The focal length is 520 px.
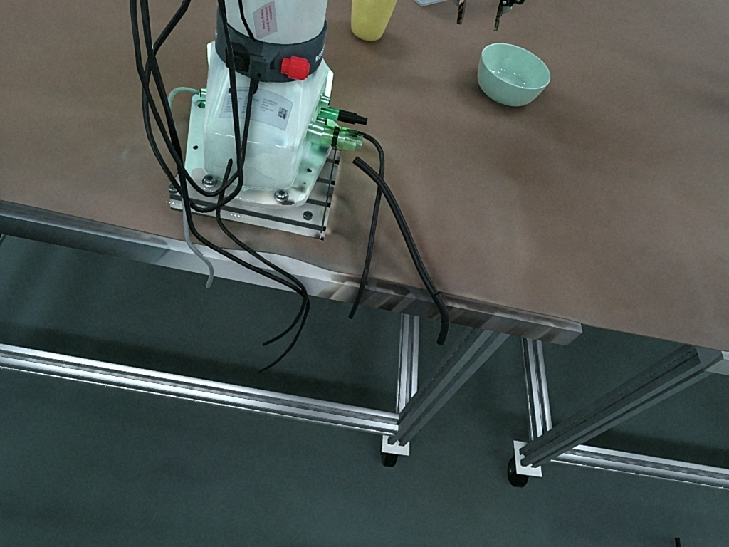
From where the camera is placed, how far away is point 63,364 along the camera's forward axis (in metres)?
1.031

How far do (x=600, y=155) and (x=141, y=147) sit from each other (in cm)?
68.3

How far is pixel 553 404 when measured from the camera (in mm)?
1417

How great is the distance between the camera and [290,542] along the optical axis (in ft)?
3.582

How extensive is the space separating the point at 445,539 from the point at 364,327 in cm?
55.1

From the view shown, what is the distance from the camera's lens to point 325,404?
1.090m

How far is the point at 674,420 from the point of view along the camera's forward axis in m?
1.475

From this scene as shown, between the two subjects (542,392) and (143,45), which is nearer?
(143,45)

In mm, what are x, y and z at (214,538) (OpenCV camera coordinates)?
(-308, 545, 1065)

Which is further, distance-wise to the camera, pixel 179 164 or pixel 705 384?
pixel 705 384

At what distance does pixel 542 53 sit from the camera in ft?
3.214

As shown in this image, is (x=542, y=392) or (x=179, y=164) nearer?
(x=179, y=164)

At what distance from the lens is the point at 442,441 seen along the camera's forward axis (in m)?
1.290

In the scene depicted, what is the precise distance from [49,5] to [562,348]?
1436 millimetres

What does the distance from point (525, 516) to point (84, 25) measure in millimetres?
1309

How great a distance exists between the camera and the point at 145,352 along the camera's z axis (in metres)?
1.253

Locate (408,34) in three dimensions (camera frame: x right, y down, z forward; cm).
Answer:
(7.7, -42.1, 91.3)
